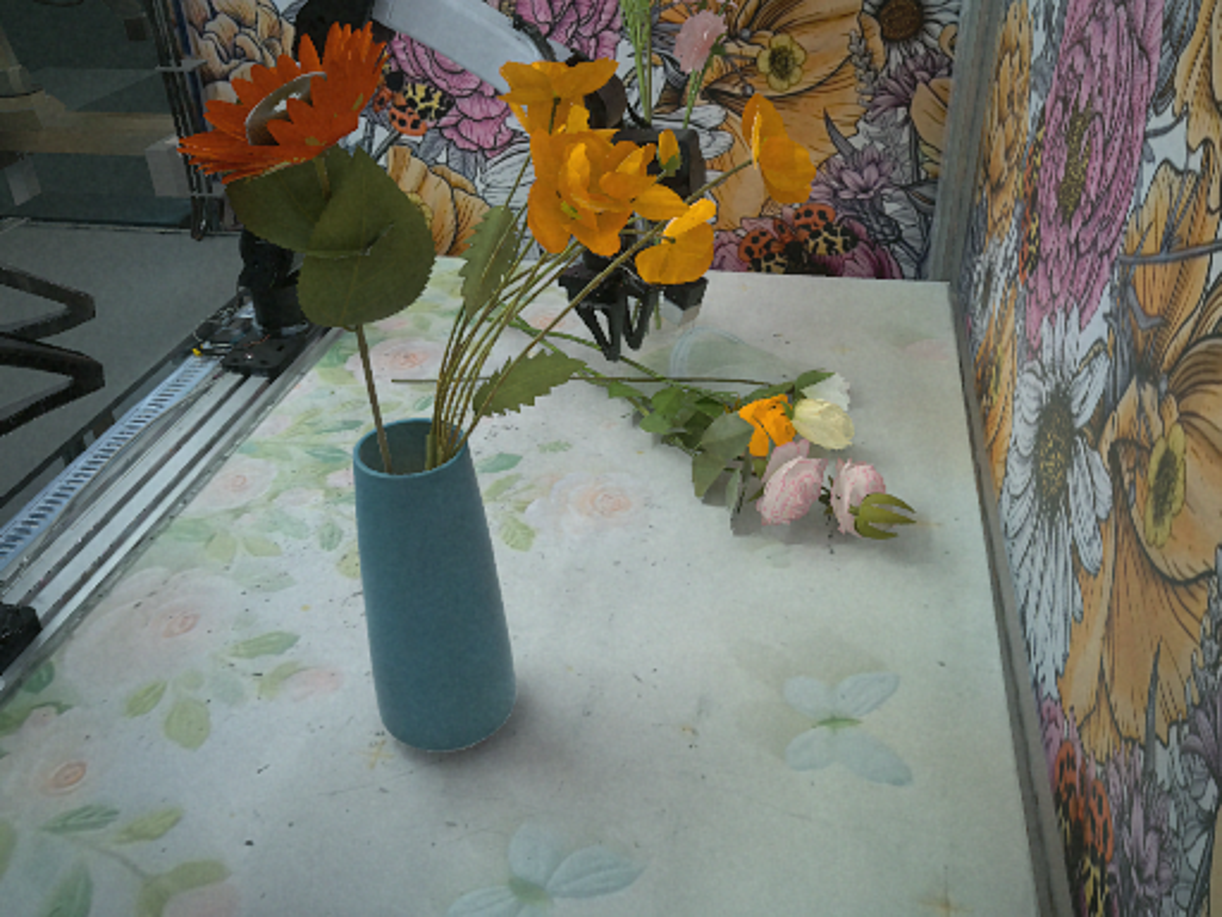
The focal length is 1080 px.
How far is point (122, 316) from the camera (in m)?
1.33
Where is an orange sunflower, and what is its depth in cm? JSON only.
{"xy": [261, 149], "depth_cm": 44.1}
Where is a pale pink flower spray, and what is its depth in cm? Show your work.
Position in the image: (803, 483)
Edge pixels: (770, 525), (804, 439)
Size in the image = sqrt((804 - 770)^2 + (525 - 439)^2) = 92 px
True size ≈ 7.8 cm
Depth = focal length * true size / size in the image = 1080 * 7.8 / 92 = 91.6 cm
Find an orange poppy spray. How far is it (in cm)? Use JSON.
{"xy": [547, 101], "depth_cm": 60.2}
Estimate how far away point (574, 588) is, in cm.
86.4
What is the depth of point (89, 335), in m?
1.29
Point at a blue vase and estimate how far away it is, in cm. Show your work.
Position in the image: (423, 696)
Edge pixels: (407, 418), (454, 749)
Size in the image = sqrt((454 - 407)^2 + (749 - 418)^2) = 334 px
True size ≈ 22.2 cm
Depth = focal length * true size / size in the image = 1080 * 22.2 / 334 = 71.8 cm
